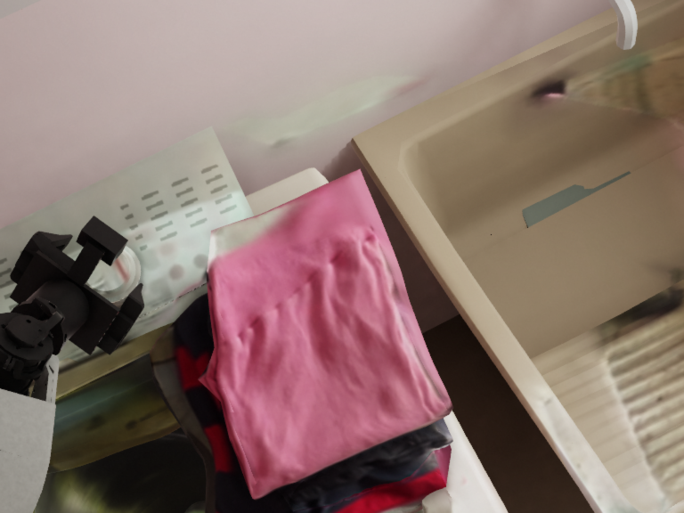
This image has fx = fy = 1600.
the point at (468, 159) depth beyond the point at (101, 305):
1.5 ft
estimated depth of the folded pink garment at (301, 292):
5.4 ft
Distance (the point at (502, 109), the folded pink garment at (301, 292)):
1.7 ft
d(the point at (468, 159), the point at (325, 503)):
2.0 ft
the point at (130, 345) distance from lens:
5.7 ft
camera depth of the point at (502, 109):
6.6 ft
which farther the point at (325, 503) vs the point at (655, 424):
the point at (655, 424)
